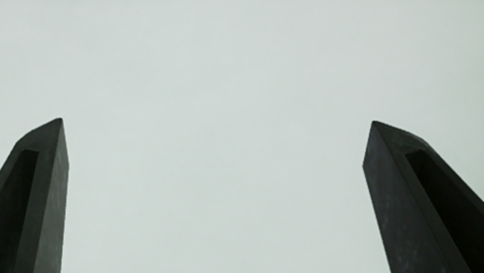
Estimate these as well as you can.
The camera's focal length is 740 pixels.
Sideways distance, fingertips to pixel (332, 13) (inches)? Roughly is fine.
Right: 2 inches.
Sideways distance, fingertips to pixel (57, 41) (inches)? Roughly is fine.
Left: 2 inches.
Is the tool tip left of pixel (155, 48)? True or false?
False.
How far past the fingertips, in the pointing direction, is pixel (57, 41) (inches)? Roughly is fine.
7 inches.
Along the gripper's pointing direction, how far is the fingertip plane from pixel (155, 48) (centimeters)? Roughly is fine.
16 centimeters.
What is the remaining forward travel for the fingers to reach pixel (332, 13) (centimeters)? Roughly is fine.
15 centimeters.
